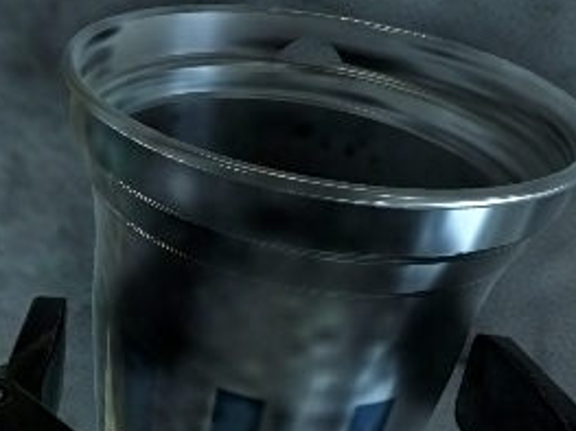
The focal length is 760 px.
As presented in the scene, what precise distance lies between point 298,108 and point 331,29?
0.78 inches

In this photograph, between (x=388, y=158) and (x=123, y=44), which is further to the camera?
(x=388, y=158)

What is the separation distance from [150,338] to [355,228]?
0.153 ft

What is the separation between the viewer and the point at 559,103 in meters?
0.15

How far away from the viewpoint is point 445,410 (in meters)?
0.23

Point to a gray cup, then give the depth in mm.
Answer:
(274, 298), 117 mm

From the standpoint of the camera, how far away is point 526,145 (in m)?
0.16

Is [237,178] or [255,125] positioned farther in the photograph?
[255,125]

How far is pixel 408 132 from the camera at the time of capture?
18.7 centimetres

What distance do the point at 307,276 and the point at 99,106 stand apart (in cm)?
4.0

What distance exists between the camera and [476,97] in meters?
0.18

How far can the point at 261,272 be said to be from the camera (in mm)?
114

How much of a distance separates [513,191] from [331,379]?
0.04 m

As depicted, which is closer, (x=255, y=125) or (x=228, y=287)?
(x=228, y=287)

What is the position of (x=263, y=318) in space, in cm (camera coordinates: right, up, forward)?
(-0.4, -1.6, 12.0)

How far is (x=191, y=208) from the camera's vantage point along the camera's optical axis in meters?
0.11

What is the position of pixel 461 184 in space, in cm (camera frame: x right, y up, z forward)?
(3.6, 0.6, 17.6)

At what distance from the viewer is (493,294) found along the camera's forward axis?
21.2 cm
